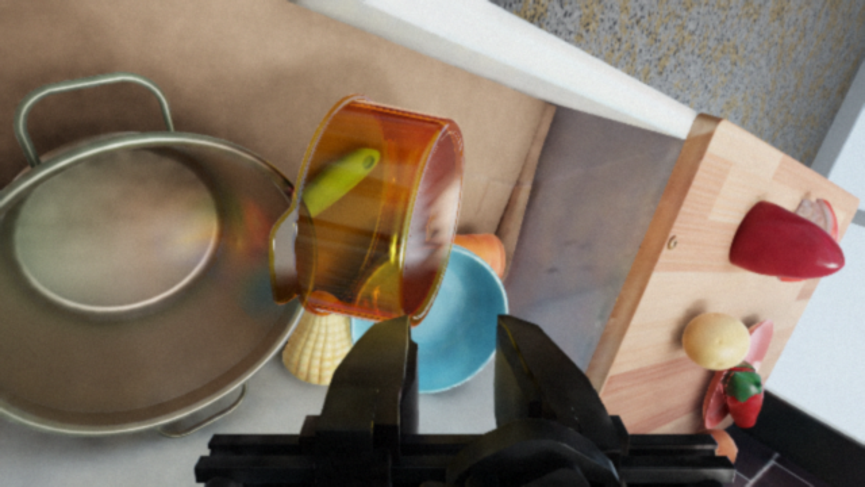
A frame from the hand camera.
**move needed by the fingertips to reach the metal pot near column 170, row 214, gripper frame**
0.096 m to the left, 0.024 m up and 0.053 m forward to get there.

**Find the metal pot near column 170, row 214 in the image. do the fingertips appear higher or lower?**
The fingertips are lower in the image.

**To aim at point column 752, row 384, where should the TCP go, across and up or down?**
Needs 0.221 m to the right and 0.144 m down to point at point column 752, row 384.

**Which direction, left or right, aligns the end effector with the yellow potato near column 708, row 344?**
I'm going with right.

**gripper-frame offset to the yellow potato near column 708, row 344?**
In the end effector's own frame, reaching the yellow potato near column 708, row 344 takes a move of 0.146 m to the right, 0.074 m down and 0.137 m forward.

